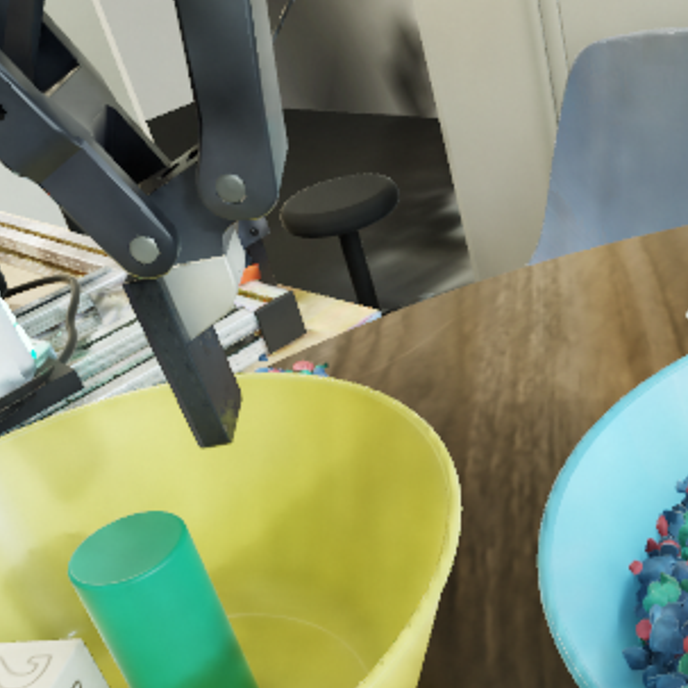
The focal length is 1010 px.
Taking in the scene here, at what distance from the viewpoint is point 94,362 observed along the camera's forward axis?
32.03 inches

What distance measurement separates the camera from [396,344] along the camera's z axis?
45.1 centimetres

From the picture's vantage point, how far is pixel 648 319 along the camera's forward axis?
16.10 inches

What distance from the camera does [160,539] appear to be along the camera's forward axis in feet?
0.784

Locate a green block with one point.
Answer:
(166,643)

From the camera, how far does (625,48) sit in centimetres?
191.6

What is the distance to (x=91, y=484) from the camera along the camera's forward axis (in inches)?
12.21

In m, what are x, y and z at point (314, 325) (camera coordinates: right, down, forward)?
(-0.022, -0.013, 0.848)

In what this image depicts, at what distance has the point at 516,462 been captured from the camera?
1.125 ft

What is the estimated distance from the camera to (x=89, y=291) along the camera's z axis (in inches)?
37.01
